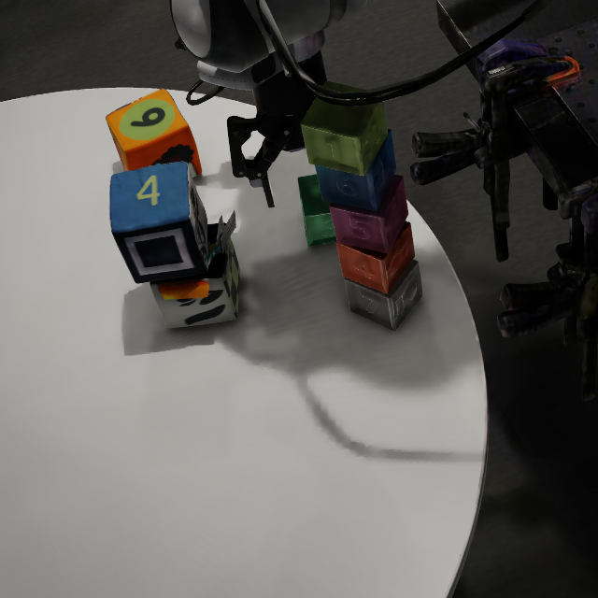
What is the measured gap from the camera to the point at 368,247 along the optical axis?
107.9cm

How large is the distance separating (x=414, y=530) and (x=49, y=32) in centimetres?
214.8

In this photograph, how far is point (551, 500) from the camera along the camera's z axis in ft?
5.934

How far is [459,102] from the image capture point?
2.423m

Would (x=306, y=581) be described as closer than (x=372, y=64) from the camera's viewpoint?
Yes

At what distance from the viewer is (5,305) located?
126.2cm

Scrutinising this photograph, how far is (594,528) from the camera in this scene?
1766 mm

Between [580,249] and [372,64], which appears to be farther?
[372,64]

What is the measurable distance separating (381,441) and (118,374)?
0.284m

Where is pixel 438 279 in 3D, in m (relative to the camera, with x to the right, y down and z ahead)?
(0.142, -0.020, 1.183)

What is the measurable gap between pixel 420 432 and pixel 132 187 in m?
0.358

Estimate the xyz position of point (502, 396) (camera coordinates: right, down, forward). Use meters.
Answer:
(0.341, 0.164, 1.946)

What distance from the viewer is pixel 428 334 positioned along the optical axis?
1.142 m

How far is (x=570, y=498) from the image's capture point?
5.922 ft

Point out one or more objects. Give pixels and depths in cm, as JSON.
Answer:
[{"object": "plush block", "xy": [169, 248], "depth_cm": 110.1}, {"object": "grey block", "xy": [409, 280], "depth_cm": 114.2}, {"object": "blue block", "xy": [355, 192], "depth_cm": 102.9}, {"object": "orange block", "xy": [373, 263], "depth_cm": 109.0}, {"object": "patterned block", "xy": [221, 298], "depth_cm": 115.8}]

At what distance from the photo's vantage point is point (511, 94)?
121.3 centimetres

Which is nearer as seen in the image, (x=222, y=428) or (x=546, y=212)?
(x=222, y=428)

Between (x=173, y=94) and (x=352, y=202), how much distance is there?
47.5 cm
